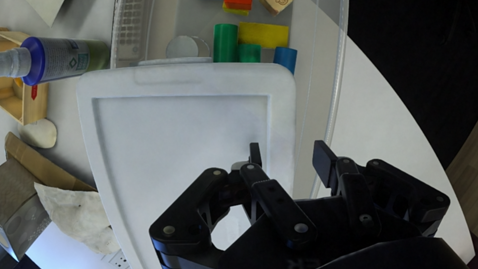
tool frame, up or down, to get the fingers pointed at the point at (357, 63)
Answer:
Up.
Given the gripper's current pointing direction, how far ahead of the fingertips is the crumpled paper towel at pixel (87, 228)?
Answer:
2.2 in.
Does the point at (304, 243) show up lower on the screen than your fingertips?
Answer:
Yep.
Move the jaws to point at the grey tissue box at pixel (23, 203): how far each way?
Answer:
15.2 in to the left; 4.9 in down.
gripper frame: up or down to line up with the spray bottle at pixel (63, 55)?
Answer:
Up.
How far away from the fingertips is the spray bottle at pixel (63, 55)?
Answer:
9.6 in.
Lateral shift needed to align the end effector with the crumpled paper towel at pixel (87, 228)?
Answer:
11.6 in to the left.
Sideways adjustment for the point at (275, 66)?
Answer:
0.4 in to the left.
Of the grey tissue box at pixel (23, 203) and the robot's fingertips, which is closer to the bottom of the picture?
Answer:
The grey tissue box at pixel (23, 203).
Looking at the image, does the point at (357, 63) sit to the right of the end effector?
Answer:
Yep.
